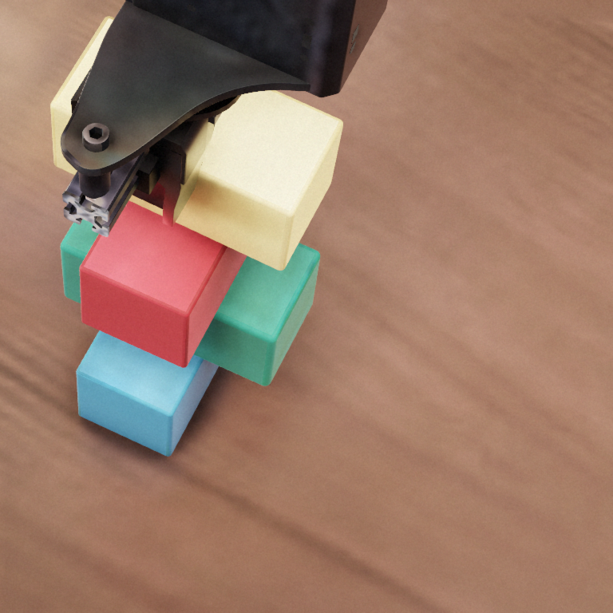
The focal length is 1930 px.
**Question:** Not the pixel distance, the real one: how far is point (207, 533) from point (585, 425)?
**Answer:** 0.111 meters

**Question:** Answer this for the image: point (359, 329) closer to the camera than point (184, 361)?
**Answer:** nope

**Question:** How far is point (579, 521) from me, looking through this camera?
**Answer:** 0.527 meters

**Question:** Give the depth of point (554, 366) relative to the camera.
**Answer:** 0.548 meters

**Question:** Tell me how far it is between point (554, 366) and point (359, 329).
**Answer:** 0.056 meters

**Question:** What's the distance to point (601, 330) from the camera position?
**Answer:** 0.554 meters

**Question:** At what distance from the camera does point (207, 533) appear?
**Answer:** 0.517 meters

